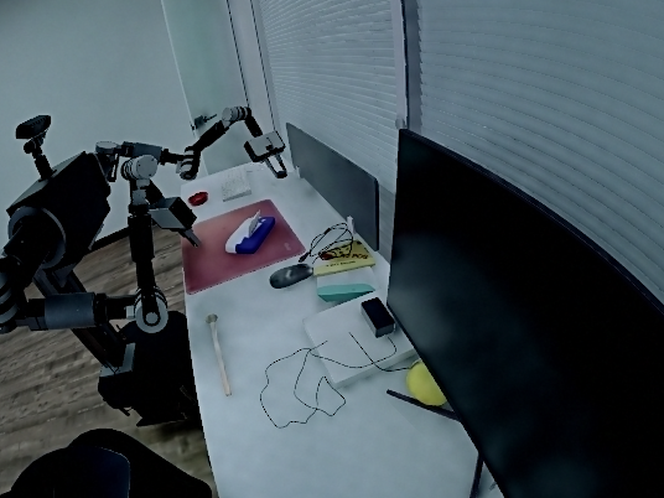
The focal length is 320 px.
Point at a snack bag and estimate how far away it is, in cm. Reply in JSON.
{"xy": [364, 260], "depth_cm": 90.2}
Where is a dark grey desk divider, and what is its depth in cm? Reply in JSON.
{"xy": [357, 206], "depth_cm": 93.7}
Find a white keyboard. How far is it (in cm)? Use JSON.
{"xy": [238, 185], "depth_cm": 141.1}
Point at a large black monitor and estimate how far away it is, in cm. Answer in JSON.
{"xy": [563, 389], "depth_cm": 24.1}
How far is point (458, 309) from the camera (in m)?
0.405
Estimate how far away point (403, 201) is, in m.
0.476
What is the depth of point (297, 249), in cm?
101.6
